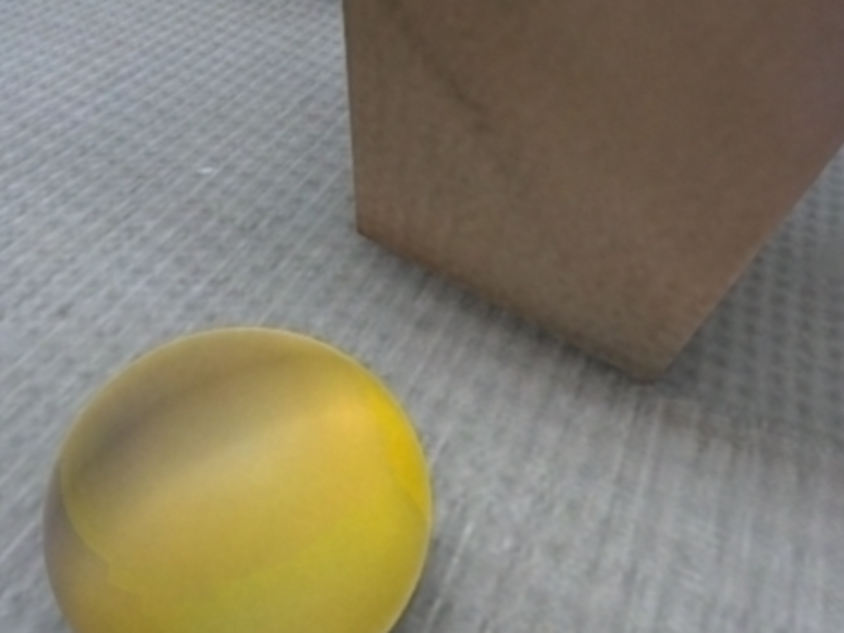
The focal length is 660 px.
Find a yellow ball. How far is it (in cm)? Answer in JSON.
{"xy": [258, 522], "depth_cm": 8.6}
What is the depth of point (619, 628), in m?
0.135
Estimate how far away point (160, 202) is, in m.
0.221
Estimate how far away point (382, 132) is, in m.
0.183
